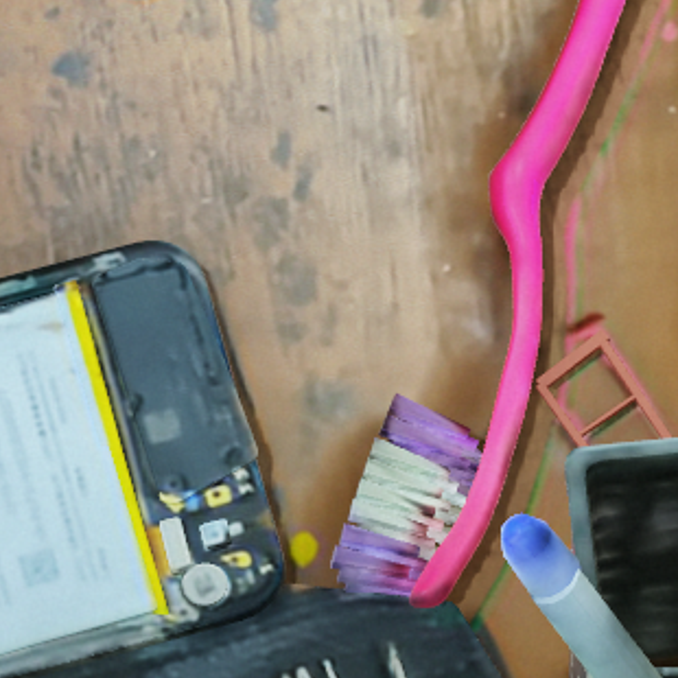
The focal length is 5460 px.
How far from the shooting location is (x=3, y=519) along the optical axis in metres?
0.92

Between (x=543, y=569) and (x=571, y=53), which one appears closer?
(x=543, y=569)

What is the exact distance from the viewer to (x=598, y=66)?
0.95m

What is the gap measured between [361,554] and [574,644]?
119mm

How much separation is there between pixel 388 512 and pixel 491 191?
6.4 centimetres

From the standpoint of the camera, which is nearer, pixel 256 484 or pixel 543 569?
pixel 543 569

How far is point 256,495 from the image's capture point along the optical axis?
3.022ft

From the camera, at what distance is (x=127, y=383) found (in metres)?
0.93

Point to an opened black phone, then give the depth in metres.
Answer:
(7, 403), 0.930 metres

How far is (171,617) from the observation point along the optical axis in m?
0.91

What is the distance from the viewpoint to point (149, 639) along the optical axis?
0.91 m

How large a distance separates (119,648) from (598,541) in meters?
0.10

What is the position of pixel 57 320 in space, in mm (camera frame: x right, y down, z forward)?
(-48, -3, 936)

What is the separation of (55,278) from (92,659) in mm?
72

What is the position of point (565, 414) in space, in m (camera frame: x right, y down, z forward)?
(0.038, 0.013, 0.928)

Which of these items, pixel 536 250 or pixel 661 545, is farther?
pixel 536 250

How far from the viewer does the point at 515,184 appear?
939 mm

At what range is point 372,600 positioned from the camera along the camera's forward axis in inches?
35.97
